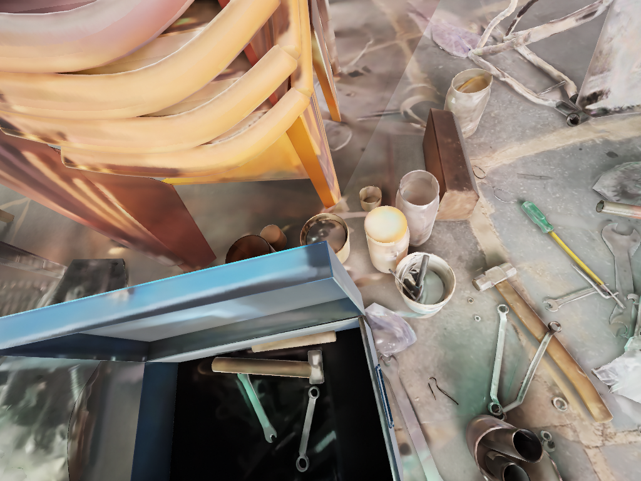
The straight-line distance between the small purple bag located at (x=383, y=324) and the brown box located at (x=444, y=151) is 43.9cm.
The small purple bag located at (x=383, y=324) is at a depth of 62.7cm.
The vector from pixel (x=333, y=274) to the cloudy jar located at (x=411, y=200) has a length of 49.1cm.
In this photo, of the brown box located at (x=444, y=151) and the blue toolbox located at (x=112, y=328), the one closer to the camera is the blue toolbox.
The mallet located at (x=312, y=372) appears at a camera distance of 53.5cm.
The estimated depth of the cloudy jar located at (x=411, y=200) from the camera is 69.1cm.
